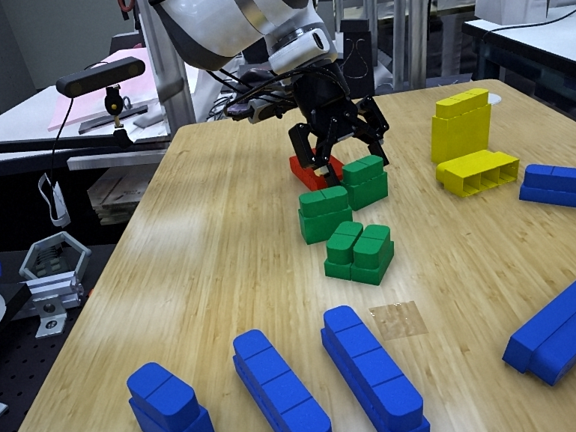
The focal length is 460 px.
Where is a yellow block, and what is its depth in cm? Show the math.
Pixel: (472, 169)
Edges: (442, 183), (518, 159)
Apparent size = sqrt((518 - 442)^2 + (183 - 159)^2) = 80 px
Actual size ≈ 10.5 cm
Depth = focal length * actual size / apparent size = 460 * 10.5 / 80 = 60.4 cm
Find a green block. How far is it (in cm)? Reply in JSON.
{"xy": [370, 255], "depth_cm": 48.8}
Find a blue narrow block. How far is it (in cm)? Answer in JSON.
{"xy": [545, 178], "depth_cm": 57.8}
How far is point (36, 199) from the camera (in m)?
1.604
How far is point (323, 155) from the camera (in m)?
0.633
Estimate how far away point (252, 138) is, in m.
0.984
